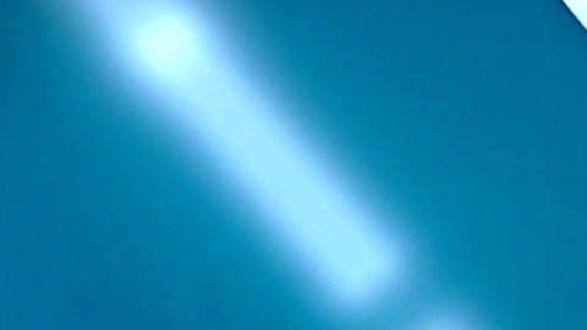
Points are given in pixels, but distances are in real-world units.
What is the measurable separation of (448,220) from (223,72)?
0.288 feet

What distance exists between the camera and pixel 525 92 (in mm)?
258

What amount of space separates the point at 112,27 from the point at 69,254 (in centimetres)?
7.5

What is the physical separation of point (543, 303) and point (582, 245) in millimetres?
23

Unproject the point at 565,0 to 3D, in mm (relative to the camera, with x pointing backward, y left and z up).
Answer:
(-254, -89, 53)

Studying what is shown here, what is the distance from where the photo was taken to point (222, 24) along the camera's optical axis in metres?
0.261

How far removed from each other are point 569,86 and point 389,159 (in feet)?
0.210

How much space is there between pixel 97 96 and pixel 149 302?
6.9cm

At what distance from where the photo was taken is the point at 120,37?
0.856 ft

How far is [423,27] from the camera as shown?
26.0 cm

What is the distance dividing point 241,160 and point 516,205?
0.091 metres

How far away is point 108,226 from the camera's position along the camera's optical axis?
258 mm

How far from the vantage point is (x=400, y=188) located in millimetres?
257

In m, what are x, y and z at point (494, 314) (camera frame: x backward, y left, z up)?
(-0.254, -0.065, -0.048)

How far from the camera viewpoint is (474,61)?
25.9 centimetres

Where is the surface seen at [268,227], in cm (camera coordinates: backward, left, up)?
(-25.7, 0.8, -2.0)

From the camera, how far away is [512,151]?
10.13 inches

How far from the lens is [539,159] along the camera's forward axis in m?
0.257
